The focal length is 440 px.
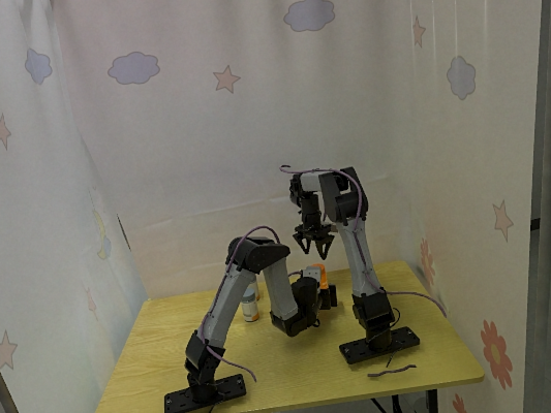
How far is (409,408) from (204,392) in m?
1.214

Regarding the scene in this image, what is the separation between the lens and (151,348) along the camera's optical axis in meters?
1.334

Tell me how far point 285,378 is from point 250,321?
11.02 inches

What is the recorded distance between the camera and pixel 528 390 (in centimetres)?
190.8

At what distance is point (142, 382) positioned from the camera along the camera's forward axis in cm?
119.6

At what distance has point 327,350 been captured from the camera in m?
1.209

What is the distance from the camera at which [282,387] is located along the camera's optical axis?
1103 millimetres

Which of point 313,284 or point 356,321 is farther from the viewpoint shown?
point 356,321

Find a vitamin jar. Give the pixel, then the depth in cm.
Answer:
(251, 306), 136.2 cm

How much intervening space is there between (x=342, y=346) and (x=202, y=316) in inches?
20.08

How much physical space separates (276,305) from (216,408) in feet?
0.942

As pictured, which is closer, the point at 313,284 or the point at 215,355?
the point at 215,355

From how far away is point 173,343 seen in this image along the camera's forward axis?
1.343 m

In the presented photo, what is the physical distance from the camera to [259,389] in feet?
3.632

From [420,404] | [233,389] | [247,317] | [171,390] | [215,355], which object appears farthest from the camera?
[420,404]

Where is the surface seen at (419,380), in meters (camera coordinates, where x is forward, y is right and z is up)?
(1.062, 0.340, -0.412)

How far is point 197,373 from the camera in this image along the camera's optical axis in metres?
1.042

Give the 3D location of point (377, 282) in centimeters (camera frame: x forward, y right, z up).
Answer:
(111.9, 25.6, -19.0)
